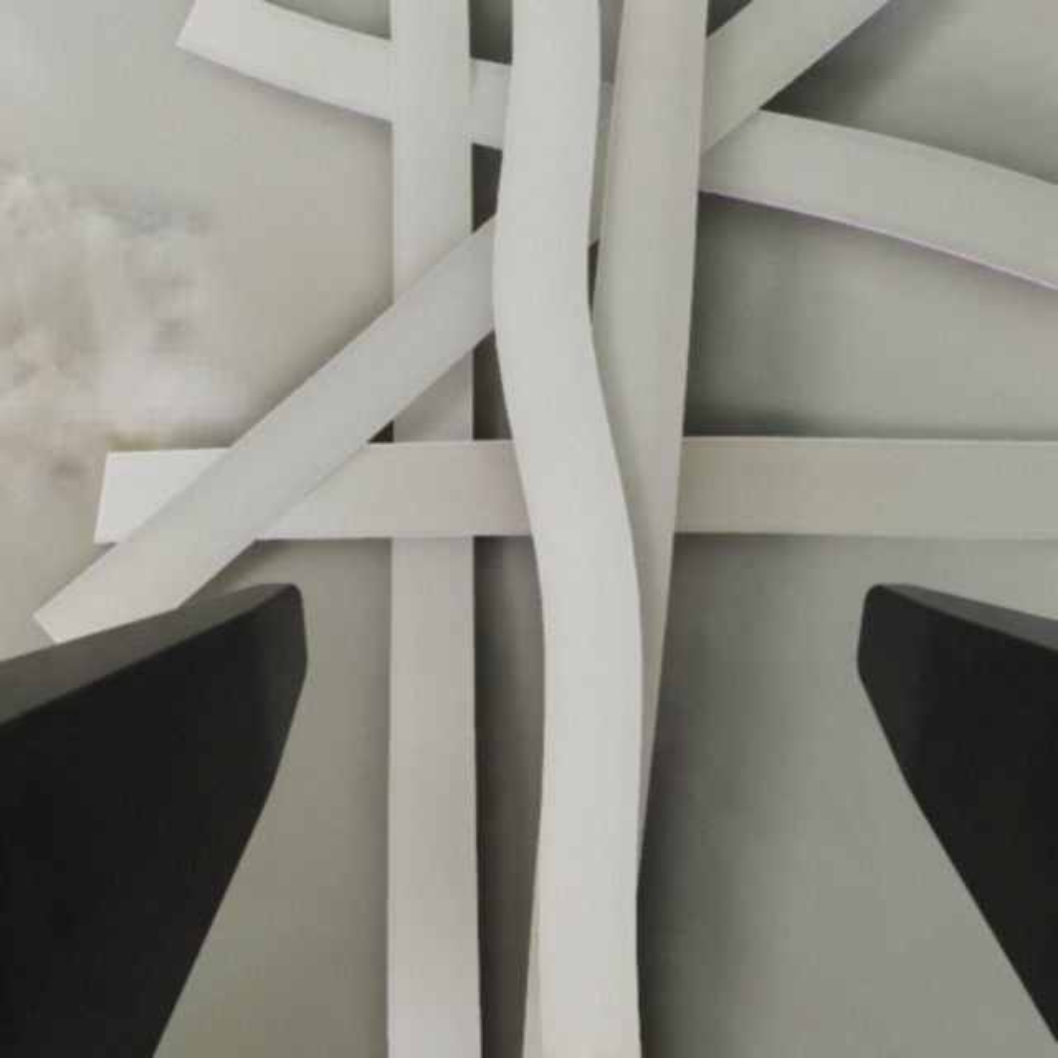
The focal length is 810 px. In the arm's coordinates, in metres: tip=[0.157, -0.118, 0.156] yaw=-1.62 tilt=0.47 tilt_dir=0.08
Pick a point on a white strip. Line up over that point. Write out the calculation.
White strip: pixel (569, 414)
Spot straight below the gripper: (583, 643)
Offset right in the picture ≈ -0.002 m
Offset up in the picture ≈ 0.044 m
Picture right, in the arm's axes = (cos(yaw), sin(yaw)) = (cos(-1.62), sin(-1.62)) = (-0.049, -0.999)
Picture up, in the arm's axes = (-sin(yaw), cos(yaw)) = (0.999, -0.049)
Move = offset right · picture right + offset up · picture up = -0.002 · (-0.049, -0.999) + 0.044 · (0.999, -0.049) = (0.044, 0.000) m
Target = tip + move = (0.157, -0.118) + (0.044, 0.000) = (0.201, -0.118) m
Length of the move = √(0.044² + 0.000²) = 0.044 m
Lined up already (within 0.02 m)? 0.044 ≥ 0.02, so no
